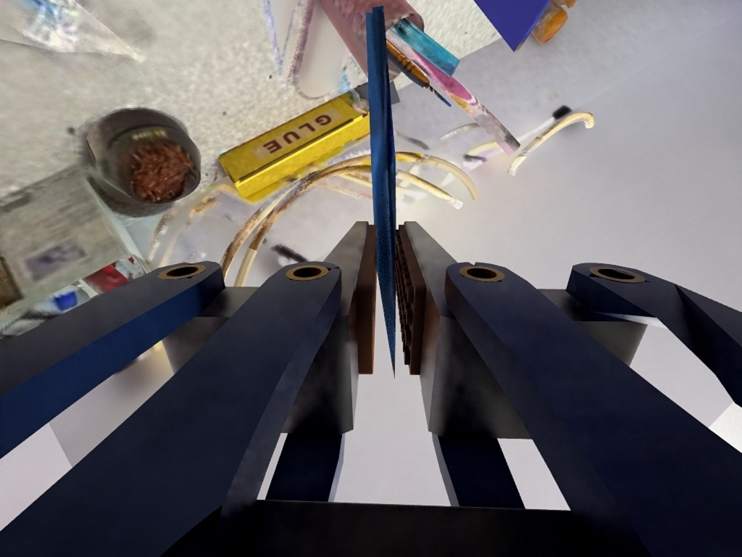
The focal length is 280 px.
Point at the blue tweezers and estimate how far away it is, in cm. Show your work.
Position in the image: (374, 54)
Opposite edges: (376, 6), (391, 362)
Apparent size = √((391 − 376)² + (362 − 6)²) = 356 px
Actual size ≈ 12.9 cm
Depth = focal length × actual size ÷ apparent size = 280 × 12.9 ÷ 356 = 10.1 cm
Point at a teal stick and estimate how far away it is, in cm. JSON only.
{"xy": [417, 38], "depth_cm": 21.1}
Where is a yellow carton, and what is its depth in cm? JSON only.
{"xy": [279, 154], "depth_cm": 31.4}
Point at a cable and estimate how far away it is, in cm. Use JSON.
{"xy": [293, 194], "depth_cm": 20.2}
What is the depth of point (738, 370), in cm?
2.3
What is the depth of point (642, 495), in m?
0.013
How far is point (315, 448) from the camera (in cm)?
4.4
